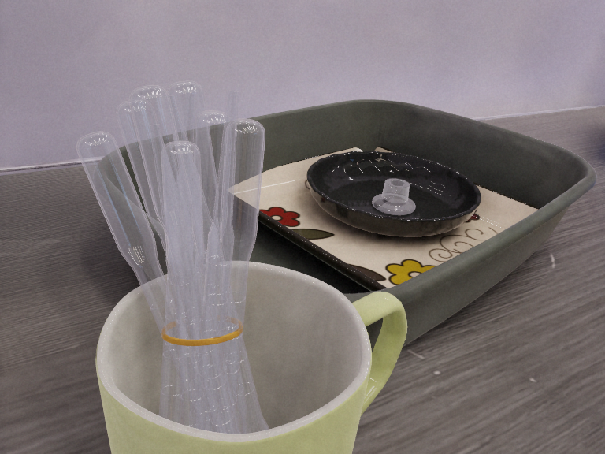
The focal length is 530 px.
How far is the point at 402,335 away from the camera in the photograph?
0.209 metres

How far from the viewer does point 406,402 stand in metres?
0.288

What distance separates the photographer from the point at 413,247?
0.424 m

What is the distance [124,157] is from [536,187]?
352mm

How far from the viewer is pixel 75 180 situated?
1.673 feet

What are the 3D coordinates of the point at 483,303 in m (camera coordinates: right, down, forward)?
(0.128, 0.054, 0.377)

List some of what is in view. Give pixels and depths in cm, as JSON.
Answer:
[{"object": "black round dish", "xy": [441, 189], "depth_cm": 50.6}, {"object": "translucent stopper", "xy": [391, 198], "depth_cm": 46.2}]

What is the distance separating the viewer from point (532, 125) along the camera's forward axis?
813mm

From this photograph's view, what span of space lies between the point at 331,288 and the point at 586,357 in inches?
9.26

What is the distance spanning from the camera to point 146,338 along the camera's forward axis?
179 mm

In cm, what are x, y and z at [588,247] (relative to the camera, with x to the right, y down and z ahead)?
(25.1, 1.8, 46.6)

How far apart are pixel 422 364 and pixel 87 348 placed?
0.643ft

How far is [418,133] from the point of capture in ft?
1.832

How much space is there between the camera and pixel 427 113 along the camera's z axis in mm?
551

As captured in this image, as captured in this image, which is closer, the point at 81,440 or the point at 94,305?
the point at 81,440

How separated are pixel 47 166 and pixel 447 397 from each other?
46.7cm

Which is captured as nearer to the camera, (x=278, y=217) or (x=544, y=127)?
(x=278, y=217)

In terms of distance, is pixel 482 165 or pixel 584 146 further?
pixel 584 146
